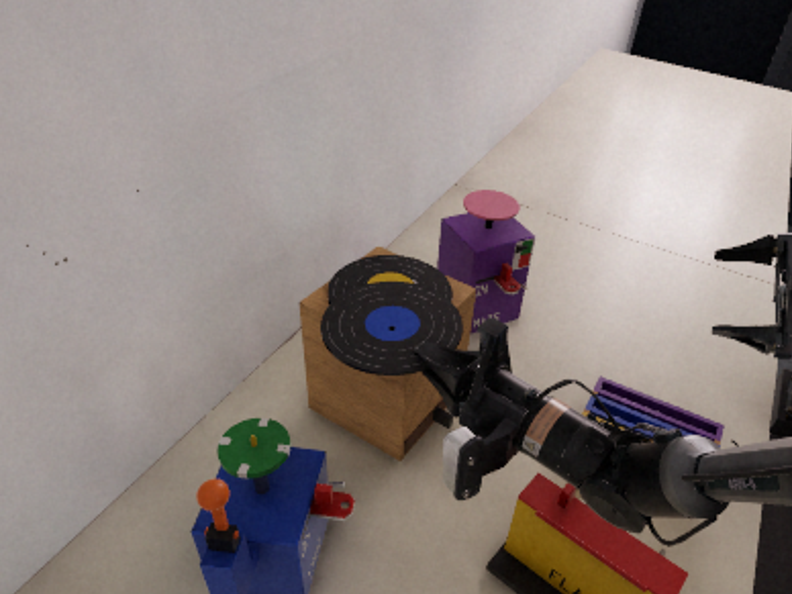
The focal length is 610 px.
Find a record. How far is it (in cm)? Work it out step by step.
Pixel: (358, 325)
Edges: (320, 328), (463, 328)
Apparent size = 463 - 320 = 143 px
Actual size: about 14.9 cm
Distance = focal length * actual size / apparent size = 610 * 14.9 / 143 = 63.6 cm
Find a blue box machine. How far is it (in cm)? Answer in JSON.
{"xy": [258, 480], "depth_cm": 58.2}
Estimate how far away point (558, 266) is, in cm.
115.5
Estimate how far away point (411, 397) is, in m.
0.724
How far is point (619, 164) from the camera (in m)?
1.529
